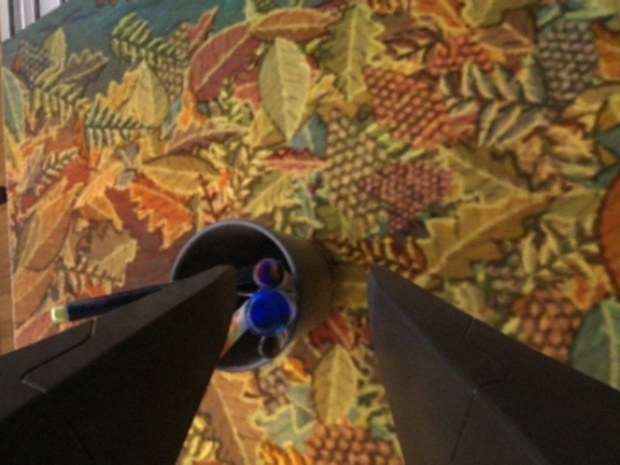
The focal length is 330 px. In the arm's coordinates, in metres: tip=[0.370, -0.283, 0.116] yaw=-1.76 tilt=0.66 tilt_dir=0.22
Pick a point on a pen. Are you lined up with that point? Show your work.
Pen: at (269, 271)
Going straight down, the gripper lands at: (380, 266)
Offset right in the picture ~ -0.021 m
Offset up in the picture ~ 0.000 m
Picture right, in the arm's axes = (cos(yaw), sin(yaw)) = (cos(-1.76), sin(-1.76)) = (-0.188, -0.982)
Picture up, in the arm's axes = (-sin(yaw), cos(yaw)) = (0.982, -0.188)
Move = offset right * picture right + offset up * picture up = -0.021 * (-0.188, -0.982) + 0.000 * (0.982, -0.188) = (0.004, 0.021) m
Goal = tip + move = (0.370, -0.283) + (0.004, 0.021) = (0.374, -0.262) m
Length of the move = sqrt(0.004**2 + 0.021**2) = 0.021 m
Lined up (within 0.02 m)? 0.021 >= 0.02, so no
